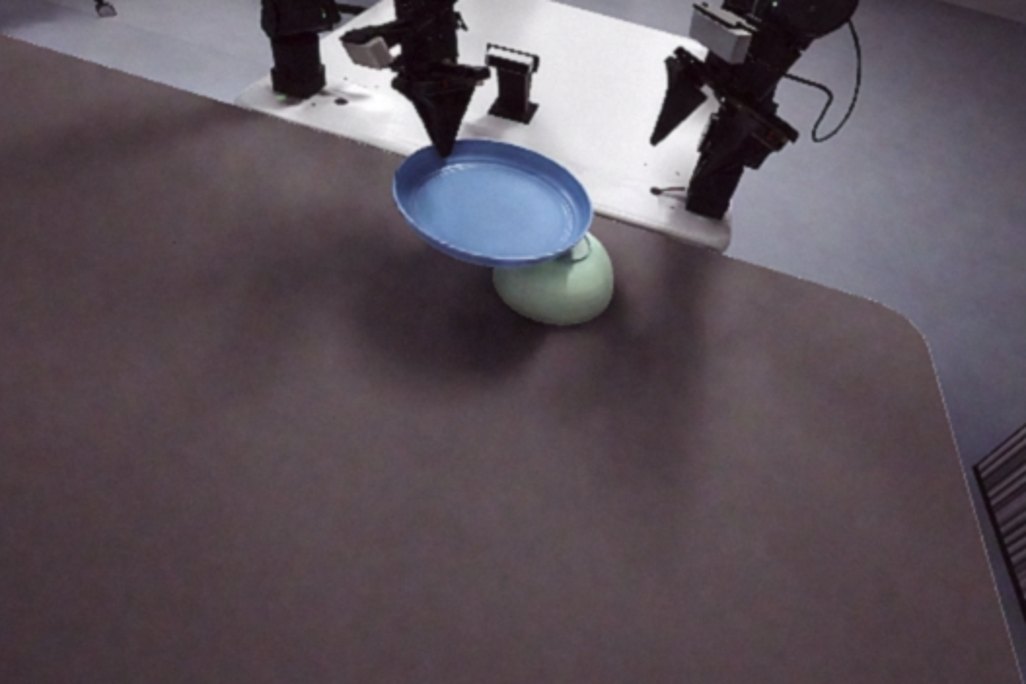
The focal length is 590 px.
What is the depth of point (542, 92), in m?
0.99
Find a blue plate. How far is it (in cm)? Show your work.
Position in the image: (452, 211)
Edges: (393, 178), (589, 227)
Size in the image = √((589 - 393)² + (227 - 178)²) = 202 px
Physical size ≈ 19.7 cm
Distance from the camera = focal length · physical size / size in the image = 590 · 19.7 / 202 = 57.5 cm
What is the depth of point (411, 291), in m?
0.61
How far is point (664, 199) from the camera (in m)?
0.82
